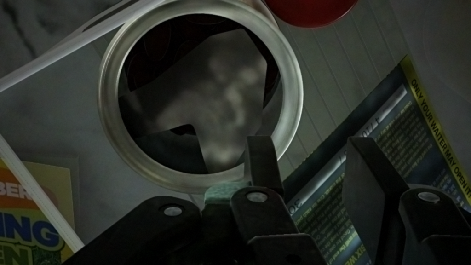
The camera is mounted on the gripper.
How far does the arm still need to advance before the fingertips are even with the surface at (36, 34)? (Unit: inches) 5.2
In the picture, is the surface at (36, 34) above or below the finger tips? above
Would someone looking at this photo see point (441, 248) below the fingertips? yes
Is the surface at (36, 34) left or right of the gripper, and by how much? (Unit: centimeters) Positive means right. -11.4
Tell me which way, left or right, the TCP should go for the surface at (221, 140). left
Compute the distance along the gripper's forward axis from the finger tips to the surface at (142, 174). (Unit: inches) 2.5
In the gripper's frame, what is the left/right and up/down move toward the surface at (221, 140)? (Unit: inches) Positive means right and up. -0.9, -0.9
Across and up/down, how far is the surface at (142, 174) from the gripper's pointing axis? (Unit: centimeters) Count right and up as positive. -5.8, -3.3
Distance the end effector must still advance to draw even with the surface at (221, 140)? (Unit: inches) 3.0
